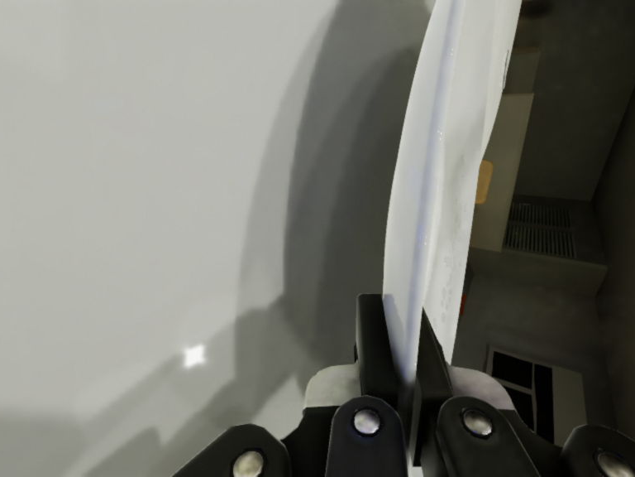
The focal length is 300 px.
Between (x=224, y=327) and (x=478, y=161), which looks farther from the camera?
(x=478, y=161)

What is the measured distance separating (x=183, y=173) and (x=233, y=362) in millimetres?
51

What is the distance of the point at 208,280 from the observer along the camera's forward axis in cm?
7.2

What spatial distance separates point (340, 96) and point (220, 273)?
7.3 cm

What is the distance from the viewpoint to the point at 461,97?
0.203 m

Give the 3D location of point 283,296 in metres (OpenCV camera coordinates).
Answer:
(-0.010, 0.019, 0.097)

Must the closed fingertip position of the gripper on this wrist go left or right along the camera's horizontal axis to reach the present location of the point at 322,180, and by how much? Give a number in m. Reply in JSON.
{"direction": "left", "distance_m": 0.020}

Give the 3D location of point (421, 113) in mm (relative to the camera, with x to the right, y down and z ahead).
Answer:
(22, -26, 61)

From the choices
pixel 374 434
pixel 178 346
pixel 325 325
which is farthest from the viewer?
pixel 325 325

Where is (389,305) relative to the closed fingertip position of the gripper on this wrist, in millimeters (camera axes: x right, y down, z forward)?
(-4, -9, -22)

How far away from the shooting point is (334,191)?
113mm

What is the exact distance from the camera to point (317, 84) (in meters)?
0.093

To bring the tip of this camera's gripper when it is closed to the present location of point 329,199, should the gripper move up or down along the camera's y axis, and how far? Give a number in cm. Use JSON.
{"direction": "up", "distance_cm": 4.0}

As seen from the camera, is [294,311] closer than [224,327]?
No

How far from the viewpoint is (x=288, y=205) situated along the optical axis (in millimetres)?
92

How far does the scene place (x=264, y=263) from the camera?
0.285ft

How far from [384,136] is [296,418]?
0.424 feet

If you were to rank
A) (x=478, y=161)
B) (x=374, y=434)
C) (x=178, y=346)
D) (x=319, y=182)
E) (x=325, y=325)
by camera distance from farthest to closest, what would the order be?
(x=478, y=161) > (x=325, y=325) > (x=319, y=182) > (x=178, y=346) > (x=374, y=434)

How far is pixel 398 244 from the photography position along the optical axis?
66mm

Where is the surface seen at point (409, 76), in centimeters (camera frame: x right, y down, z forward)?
(5.1, -8.9, 16.1)

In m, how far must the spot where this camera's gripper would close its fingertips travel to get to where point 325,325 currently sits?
0.038

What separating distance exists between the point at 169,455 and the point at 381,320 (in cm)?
5.7

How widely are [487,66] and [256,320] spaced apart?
0.238 meters

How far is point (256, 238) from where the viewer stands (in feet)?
0.271

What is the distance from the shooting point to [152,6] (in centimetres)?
5.3

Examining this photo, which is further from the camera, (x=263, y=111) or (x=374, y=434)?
(x=263, y=111)

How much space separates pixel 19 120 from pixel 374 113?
116mm
